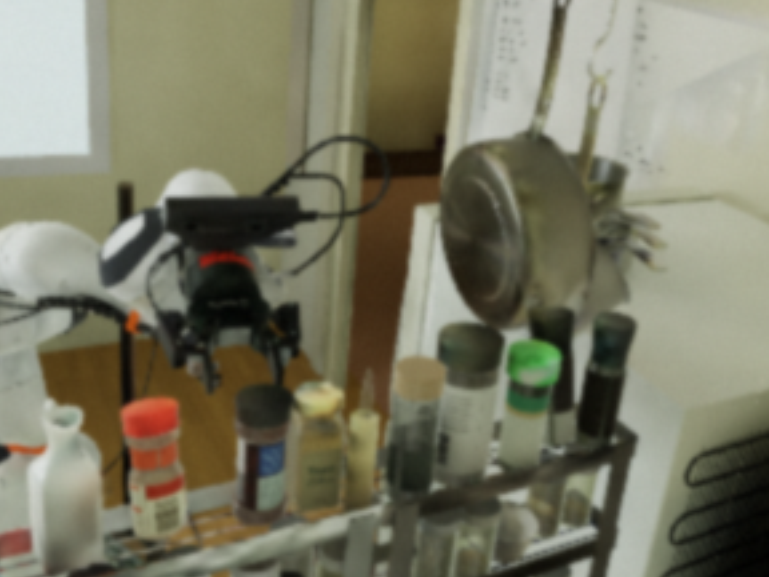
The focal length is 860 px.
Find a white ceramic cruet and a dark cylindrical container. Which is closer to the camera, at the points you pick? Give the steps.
White ceramic cruet: at (57, 476), depth: about 65.3 cm
Dark cylindrical container: at (604, 369), depth: about 91.0 cm
Comparison: 65.3 < 91.0
Closer: white ceramic cruet
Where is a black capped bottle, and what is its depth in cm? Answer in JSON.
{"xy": [263, 458], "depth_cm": 73.9}
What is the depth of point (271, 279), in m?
0.94
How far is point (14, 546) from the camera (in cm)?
70.1
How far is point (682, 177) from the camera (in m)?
2.12
